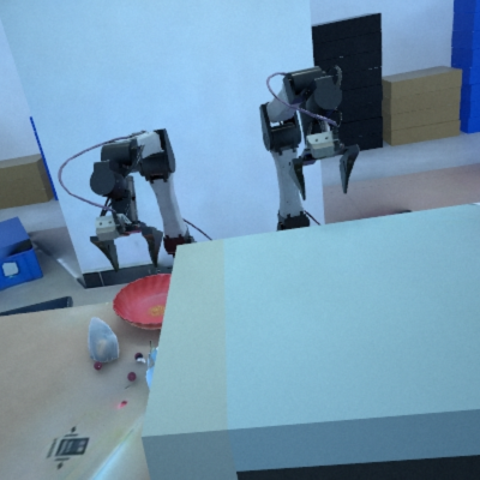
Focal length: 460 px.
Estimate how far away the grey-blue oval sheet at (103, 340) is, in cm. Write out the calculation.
Real size ≈ 10.2 cm
Endpoints: (103, 321), (103, 362)
Apparent size = 362 - 321 = 41 px
Distance = focal length × real size / apparent size = 460 × 10.2 / 41 = 114.4 cm
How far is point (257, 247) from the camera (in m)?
0.911
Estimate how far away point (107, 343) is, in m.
1.109
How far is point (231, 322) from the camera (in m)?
0.704
